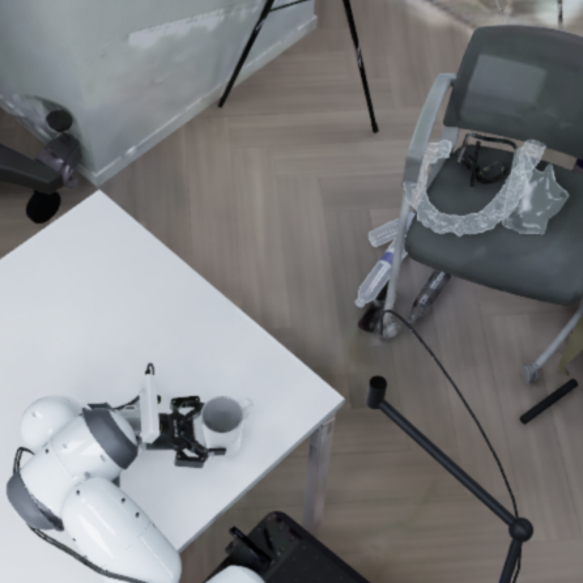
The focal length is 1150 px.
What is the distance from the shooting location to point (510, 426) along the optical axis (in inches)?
127.63

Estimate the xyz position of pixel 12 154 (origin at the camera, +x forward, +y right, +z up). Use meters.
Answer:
(3.435, -0.837, 0.410)

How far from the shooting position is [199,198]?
3.668 m

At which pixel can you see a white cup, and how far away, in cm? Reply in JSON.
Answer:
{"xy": [228, 429], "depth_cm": 238.1}

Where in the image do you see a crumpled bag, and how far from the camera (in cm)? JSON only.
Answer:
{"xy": [544, 195], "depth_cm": 300.1}

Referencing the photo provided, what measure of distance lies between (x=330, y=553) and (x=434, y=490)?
3.141ft

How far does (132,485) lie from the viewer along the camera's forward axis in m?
2.317

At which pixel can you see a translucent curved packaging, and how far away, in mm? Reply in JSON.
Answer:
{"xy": [435, 150], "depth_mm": 3167}

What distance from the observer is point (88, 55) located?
3262 millimetres

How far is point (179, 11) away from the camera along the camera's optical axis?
3.461 meters

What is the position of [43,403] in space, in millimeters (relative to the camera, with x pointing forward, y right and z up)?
(1821, -394, -178)

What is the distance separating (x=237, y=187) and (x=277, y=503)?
3.600 ft

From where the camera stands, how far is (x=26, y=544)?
223.9 cm

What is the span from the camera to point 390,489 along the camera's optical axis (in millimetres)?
3123

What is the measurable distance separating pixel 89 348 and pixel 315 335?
102.9 centimetres

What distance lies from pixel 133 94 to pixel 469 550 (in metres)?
1.681

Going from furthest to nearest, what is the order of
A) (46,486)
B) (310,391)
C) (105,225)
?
1. (105,225)
2. (310,391)
3. (46,486)

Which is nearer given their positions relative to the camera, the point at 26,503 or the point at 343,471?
the point at 26,503

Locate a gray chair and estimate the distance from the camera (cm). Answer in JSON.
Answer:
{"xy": [571, 77], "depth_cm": 300.5}

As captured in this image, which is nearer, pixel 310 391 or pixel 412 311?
pixel 310 391

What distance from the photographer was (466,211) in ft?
10.183
